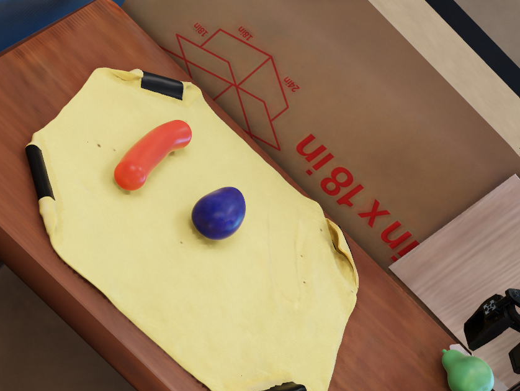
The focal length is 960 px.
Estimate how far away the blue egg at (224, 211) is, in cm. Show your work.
Real size ~ 4.8 cm
Endpoints: (194, 227), (245, 202)
Apparent size = sqrt((245 - 194)**2 + (227 - 202)**2) = 57 px
Distance from the camera = focal length * real size / apparent size = 960 * 4.8 / 57 = 80.8 cm
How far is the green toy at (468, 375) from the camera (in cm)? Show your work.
Real size ~ 4.0 cm
Endpoints: (447, 375), (493, 375)
Apparent size = 493 - 447 = 46 px
Distance from the camera = focal length * real size / apparent size = 960 * 4.0 / 46 = 83.5 cm
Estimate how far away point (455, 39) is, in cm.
117.6
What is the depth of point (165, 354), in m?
0.667
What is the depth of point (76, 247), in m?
0.669
